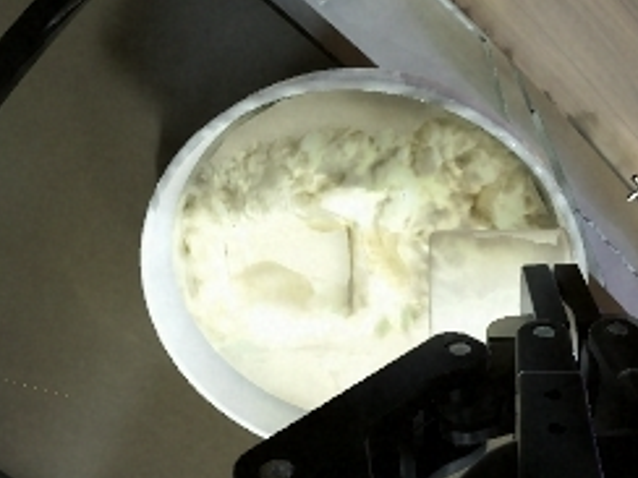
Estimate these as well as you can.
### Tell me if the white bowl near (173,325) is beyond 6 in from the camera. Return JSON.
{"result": true}

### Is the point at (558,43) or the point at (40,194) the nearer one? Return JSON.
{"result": "point at (40,194)"}

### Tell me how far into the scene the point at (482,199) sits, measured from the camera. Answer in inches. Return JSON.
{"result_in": 8.3}

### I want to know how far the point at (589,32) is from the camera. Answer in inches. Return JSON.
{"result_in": 41.0}

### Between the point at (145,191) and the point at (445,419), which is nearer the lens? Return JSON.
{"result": "point at (445,419)"}

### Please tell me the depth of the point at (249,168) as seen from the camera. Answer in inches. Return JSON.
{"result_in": 8.7}

